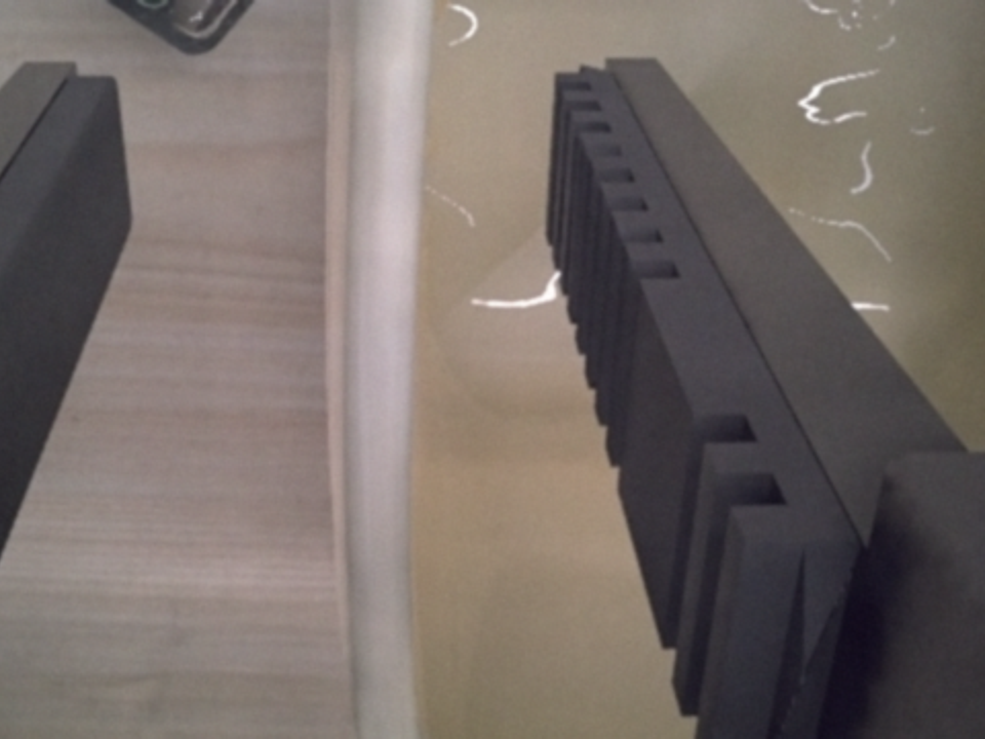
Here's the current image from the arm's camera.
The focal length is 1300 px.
What's the planar correction from the current tool axis to point [29, 577]? [millimeters] Answer: left by 87; down by 180
Would point [29, 577] remain out ahead of the end effector after it moves 110 mm forward? True or false? Answer: True
Gripper fingertips — closer to point [298, 72] or point [54, 512]? Answer: point [298, 72]
